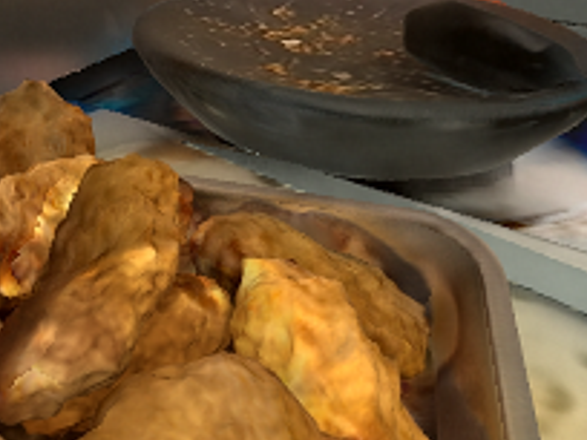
Find the distance between the spot at pixel (263,70) and the camera.
1) 183.0 cm
2) 87.2 cm
3) 41.6 cm
Answer: 3
the depth at the spot at pixel (102,263)?
1) 16.2 cm
2) 27.3 cm
Answer: 1
How much distance separates the camera from the spot at pixel (421,337)?
1) 23.0 cm
2) 16.3 cm
Answer: 1
Camera distance of the spot at pixel (410,125)?
1) 61.6 cm
2) 31.0 cm
3) 7.8 cm
4) 15.6 cm
Answer: 2
Looking at this photo, what's the depth of the spot at pixel (556,73)?
1) 64.9 cm
2) 11.2 cm
3) 36.2 cm
4) 20.2 cm
Answer: 3
